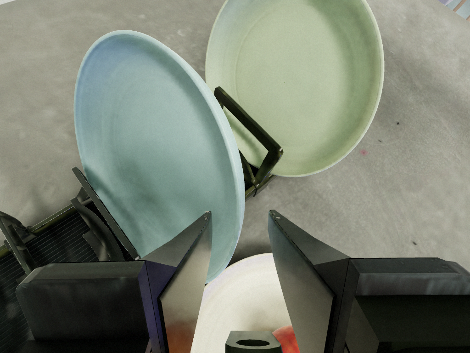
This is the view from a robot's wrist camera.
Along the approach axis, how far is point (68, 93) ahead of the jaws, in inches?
About 9.7 inches along the axis.
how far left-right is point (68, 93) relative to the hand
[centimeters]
For point (68, 93): 22.2 centimeters left.
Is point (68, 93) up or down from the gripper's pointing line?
Move the gripper up.
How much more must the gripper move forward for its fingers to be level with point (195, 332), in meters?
Around 0.055 meters to go.
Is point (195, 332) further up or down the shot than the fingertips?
Point (195, 332) is further down in the shot.
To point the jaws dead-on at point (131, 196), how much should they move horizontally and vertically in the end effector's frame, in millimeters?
It's 108 millimeters left and 45 millimeters down.
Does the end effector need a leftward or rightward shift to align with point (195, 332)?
Hmm, left.
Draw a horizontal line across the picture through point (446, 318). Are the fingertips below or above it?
In the picture, the fingertips are above point (446, 318).
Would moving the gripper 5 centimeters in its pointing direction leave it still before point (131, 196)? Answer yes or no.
yes
